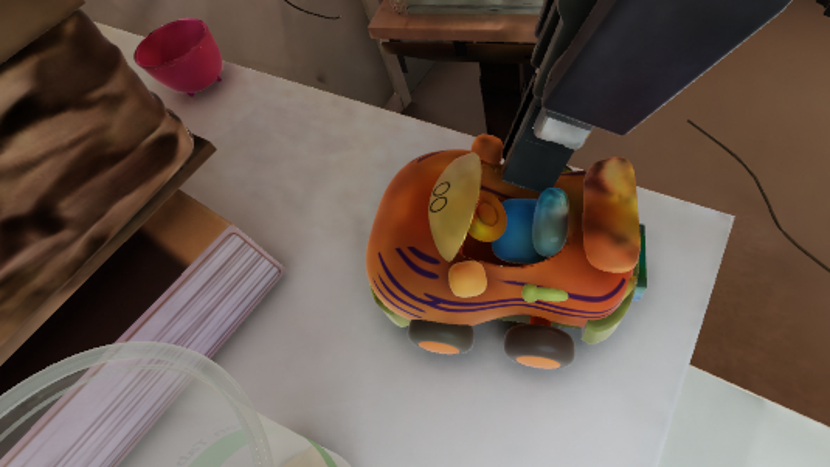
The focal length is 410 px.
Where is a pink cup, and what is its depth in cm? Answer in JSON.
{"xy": [194, 67], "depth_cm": 31.0}
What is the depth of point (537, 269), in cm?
15.6
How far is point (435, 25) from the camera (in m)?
0.913
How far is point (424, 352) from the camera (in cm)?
19.7
